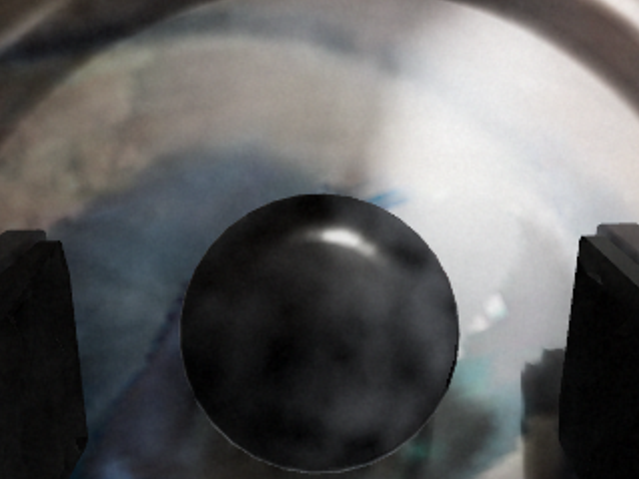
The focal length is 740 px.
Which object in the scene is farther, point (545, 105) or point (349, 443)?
point (545, 105)

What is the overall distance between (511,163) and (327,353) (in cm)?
4.0

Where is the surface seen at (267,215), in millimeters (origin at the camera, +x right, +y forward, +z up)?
(-5, 77, 2)

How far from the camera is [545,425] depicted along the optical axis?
0.089m

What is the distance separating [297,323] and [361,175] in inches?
1.20

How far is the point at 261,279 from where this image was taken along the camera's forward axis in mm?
74

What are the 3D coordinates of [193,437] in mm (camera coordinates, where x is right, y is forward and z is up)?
(-15, 90, -24)

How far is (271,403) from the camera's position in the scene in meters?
0.071

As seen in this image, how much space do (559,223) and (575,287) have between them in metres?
0.022

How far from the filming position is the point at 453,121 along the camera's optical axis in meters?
0.099

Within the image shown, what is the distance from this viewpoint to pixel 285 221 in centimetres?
7.6

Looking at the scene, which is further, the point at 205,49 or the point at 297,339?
the point at 205,49

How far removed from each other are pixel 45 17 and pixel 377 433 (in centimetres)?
6.9

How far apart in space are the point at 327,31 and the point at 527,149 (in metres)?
0.031

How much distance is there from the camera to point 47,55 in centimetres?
9.9

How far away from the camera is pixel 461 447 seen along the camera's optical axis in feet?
0.292

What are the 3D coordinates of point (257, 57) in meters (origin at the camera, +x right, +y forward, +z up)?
(-0.009, 0.102, 0.025)

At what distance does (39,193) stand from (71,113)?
0.012 meters

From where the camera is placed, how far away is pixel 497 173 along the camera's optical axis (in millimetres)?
97

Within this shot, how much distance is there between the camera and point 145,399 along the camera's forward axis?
9.2 centimetres

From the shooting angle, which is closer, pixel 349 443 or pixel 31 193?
pixel 349 443
